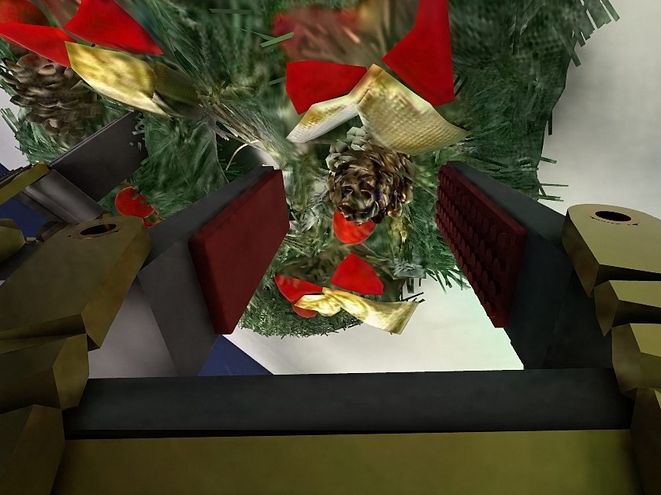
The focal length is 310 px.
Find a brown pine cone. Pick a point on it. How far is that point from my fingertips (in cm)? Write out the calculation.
Where the fingertips would meet: at (360, 195), depth ≈ 10.8 cm
Brown pine cone: at (365, 193), depth ≈ 11.4 cm
Ahead = object depth - fingertip depth = 11.4 - 10.8 = 0.6 cm
Right of the fingertips ≈ 0.2 cm
Down from the fingertips ≈ -0.2 cm
Total distance = √(ahead² + right² + down²) = √(0.6² + 0.2² + (-0.2)²) = 0.7 cm
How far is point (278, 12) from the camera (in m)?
0.125
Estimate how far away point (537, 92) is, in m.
0.091
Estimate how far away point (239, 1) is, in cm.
12.6
